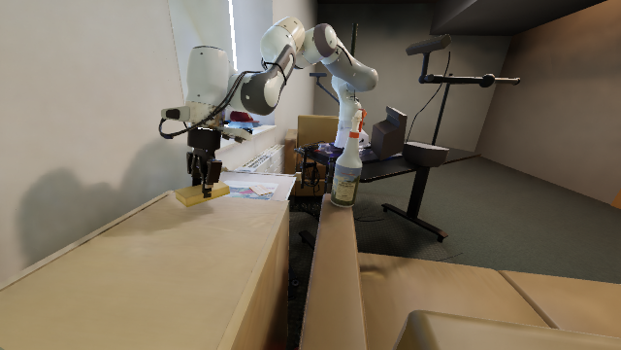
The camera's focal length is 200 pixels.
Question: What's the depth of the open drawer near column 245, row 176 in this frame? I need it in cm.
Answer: 91.3cm.

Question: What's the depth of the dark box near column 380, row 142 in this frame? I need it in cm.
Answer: 103.8cm.

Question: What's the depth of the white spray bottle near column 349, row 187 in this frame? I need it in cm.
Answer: 64.9cm.

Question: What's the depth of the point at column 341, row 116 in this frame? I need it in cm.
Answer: 105.7cm.

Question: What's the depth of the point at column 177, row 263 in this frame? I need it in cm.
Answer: 37.5cm.

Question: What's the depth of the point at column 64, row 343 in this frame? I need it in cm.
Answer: 24.9cm.

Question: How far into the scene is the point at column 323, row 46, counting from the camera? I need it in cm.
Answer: 69.9cm.

